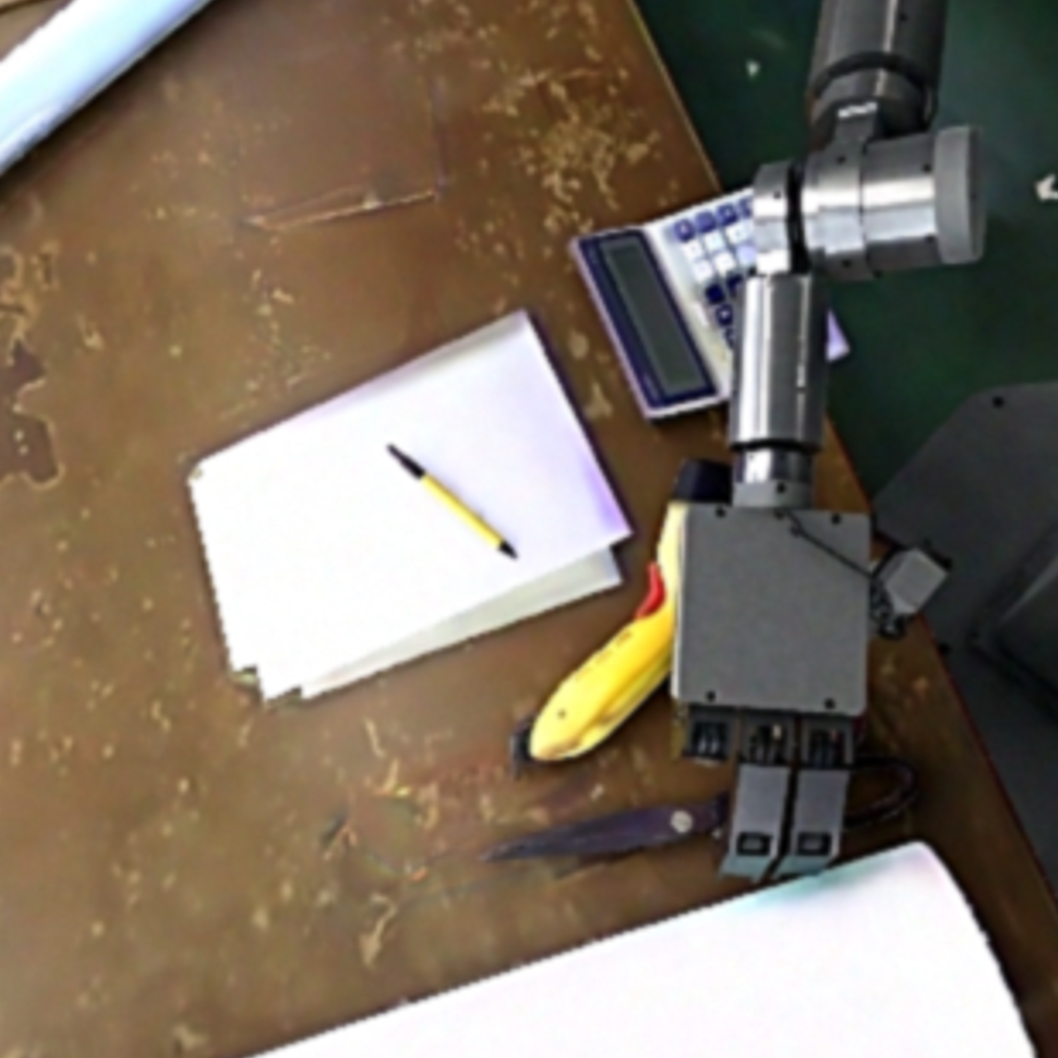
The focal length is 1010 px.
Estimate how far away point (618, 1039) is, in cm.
50.6
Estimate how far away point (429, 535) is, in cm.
75.1
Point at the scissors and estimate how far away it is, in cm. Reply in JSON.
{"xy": [648, 830], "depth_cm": 65.3}
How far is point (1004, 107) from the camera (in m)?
1.752
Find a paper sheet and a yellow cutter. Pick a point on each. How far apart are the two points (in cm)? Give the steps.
Paper sheet: at (323, 508), depth ≈ 77.3 cm
Yellow cutter: at (618, 672), depth ≈ 65.1 cm
Gap in the image plane ≈ 24.3 cm
Depth gap = 77.3 − 65.1 = 12.2 cm
Distance = √(gap in the image plane² + depth gap²) = √(24.3² + 12.2²) = 27.2 cm
